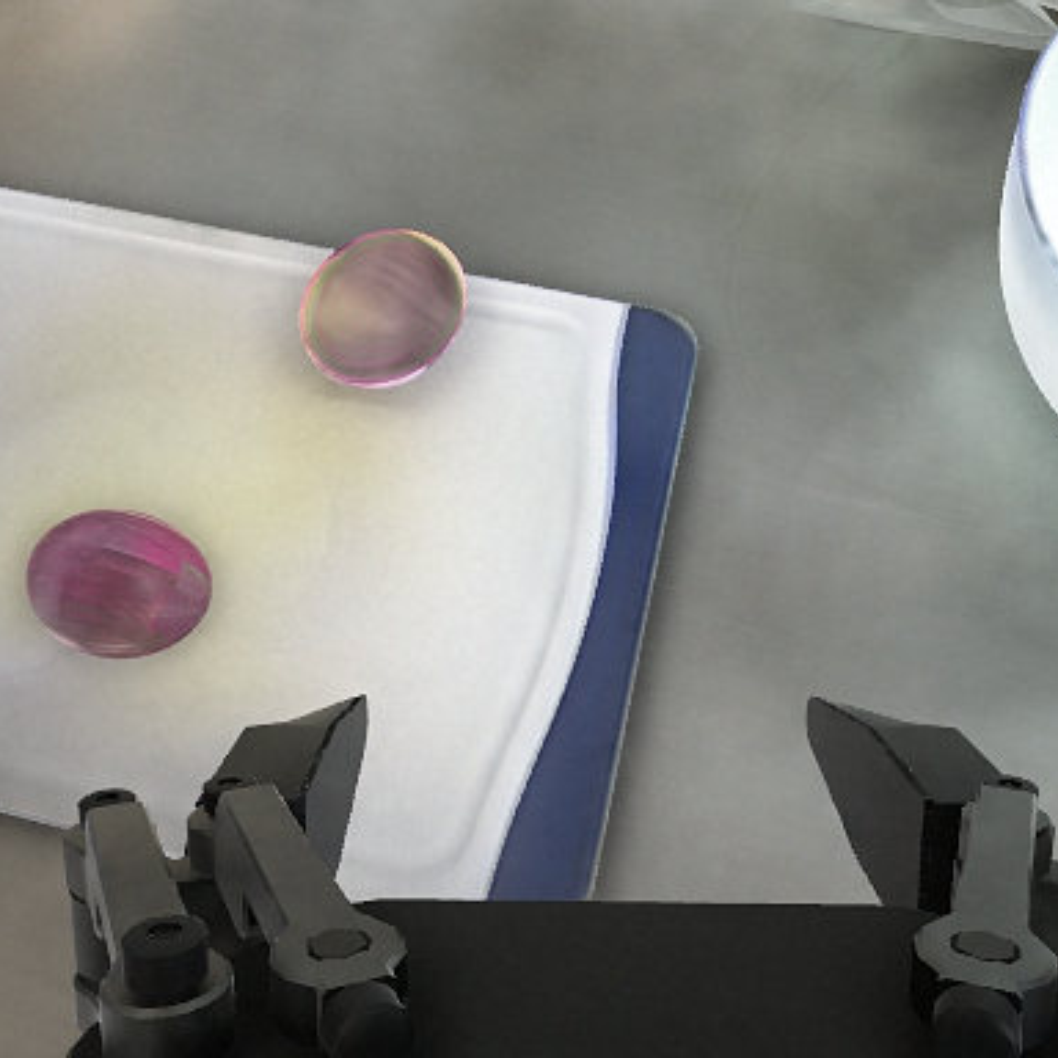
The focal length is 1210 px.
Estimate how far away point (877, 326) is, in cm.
40.3
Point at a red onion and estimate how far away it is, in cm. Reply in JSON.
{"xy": [133, 599], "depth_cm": 33.1}
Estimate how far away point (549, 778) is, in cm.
32.8
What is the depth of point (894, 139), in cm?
43.7
